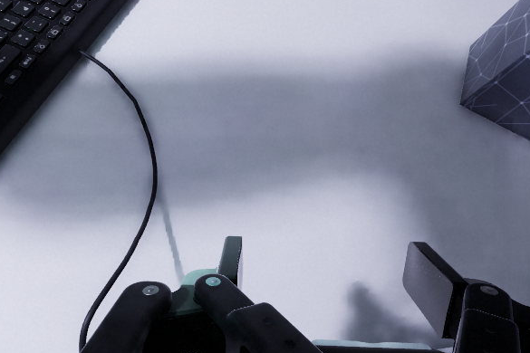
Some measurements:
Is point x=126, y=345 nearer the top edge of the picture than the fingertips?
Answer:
no
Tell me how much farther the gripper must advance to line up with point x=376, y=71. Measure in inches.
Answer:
11.8 in
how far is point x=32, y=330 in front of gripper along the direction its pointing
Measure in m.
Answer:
0.062 m
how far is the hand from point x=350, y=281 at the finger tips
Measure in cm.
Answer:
17.5 cm
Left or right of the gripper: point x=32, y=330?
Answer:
left
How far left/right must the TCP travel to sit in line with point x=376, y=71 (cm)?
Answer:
right by 11.1 cm
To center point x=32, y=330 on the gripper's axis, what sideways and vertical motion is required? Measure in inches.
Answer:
left by 7.3 in, down by 3.6 in
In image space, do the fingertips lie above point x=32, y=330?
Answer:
yes
